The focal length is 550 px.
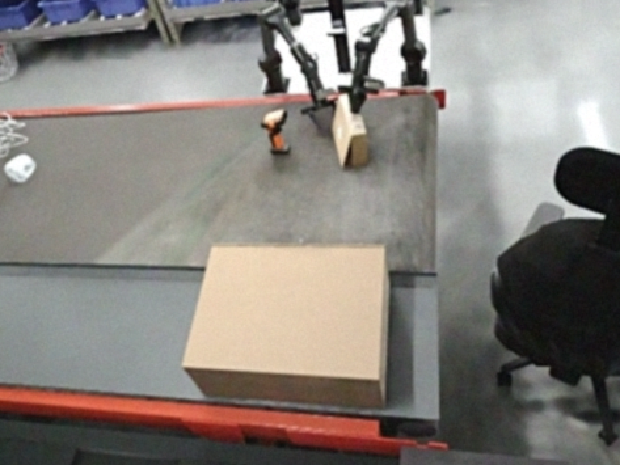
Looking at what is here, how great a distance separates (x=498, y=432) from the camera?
2.097 m

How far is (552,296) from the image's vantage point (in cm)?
136.2

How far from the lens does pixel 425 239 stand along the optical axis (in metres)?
1.709

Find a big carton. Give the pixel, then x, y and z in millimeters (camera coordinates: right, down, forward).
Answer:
[308, 294], at (-4, 152, 1394)

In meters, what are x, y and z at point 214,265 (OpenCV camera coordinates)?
(-0.260, 0.086, 1.492)

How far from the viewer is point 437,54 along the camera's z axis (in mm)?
3650

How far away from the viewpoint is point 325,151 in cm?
203.2

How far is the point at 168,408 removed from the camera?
4.913 ft

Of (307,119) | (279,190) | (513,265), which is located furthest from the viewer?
(307,119)

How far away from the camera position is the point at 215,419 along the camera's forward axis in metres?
1.456

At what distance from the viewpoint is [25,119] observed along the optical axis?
250.6cm

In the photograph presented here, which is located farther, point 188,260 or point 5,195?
point 5,195

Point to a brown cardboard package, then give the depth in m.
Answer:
(350,132), 1.846 m

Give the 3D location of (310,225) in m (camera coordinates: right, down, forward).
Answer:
(-0.001, -0.024, 1.815)

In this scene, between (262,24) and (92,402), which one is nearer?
(92,402)

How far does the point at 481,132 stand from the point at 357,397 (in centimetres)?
218.1

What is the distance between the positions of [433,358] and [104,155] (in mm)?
1553

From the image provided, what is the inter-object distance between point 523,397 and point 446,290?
21.48 inches

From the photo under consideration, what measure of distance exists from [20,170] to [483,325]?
2.015m
